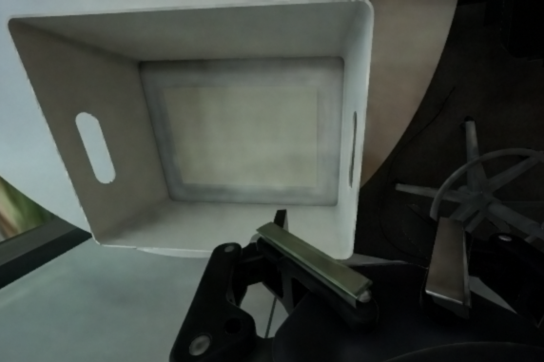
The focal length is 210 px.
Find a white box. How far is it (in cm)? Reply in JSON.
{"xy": [204, 162], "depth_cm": 40.9}
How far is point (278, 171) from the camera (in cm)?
40.2
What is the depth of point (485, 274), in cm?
10.9
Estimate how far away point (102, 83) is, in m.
0.310
